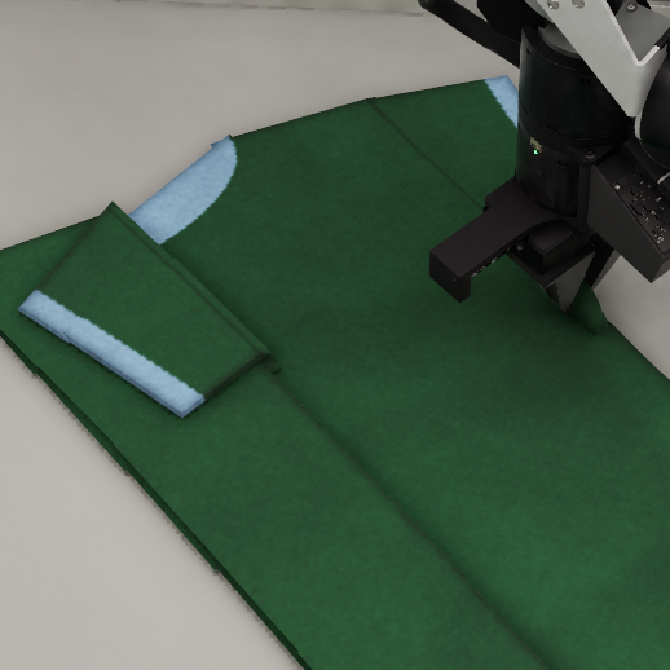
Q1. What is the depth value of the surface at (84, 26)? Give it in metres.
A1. 1.49 metres

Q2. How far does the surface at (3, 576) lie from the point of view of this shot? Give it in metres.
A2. 1.26 metres

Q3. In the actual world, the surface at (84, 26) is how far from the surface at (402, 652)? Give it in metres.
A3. 0.43 metres

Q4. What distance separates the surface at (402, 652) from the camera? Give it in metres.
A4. 1.24 metres

